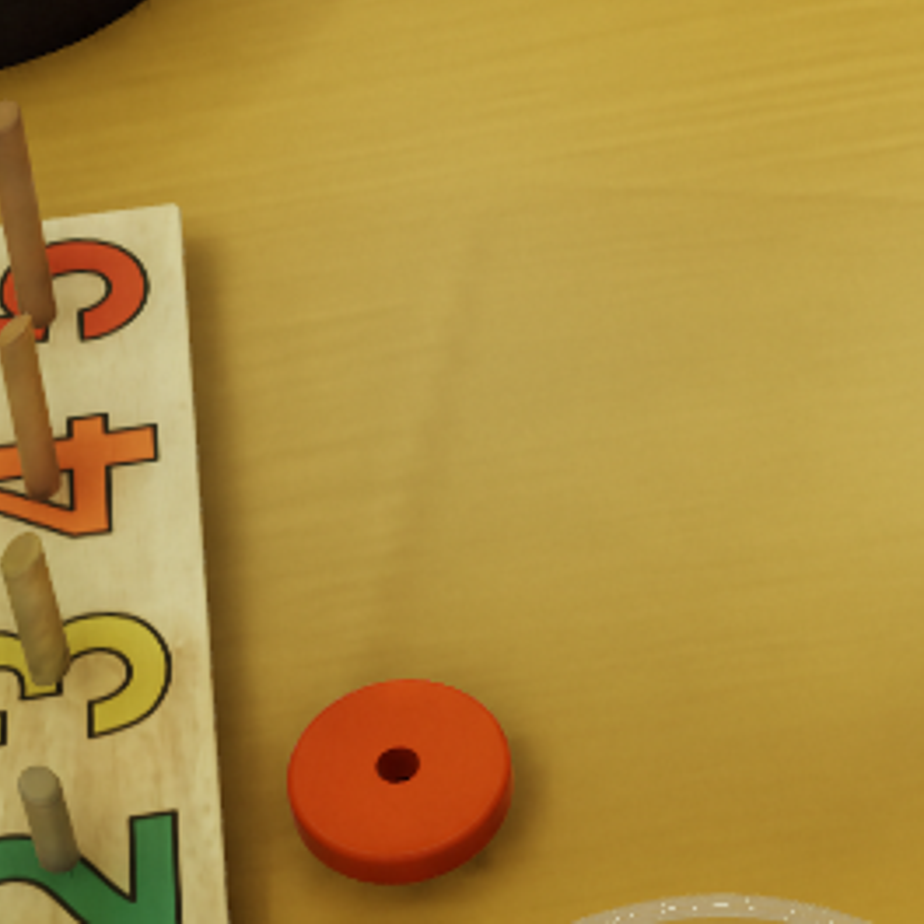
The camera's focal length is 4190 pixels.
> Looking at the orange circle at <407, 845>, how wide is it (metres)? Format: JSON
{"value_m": 0.038}
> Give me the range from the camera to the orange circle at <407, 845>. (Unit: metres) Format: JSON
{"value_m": 0.701}
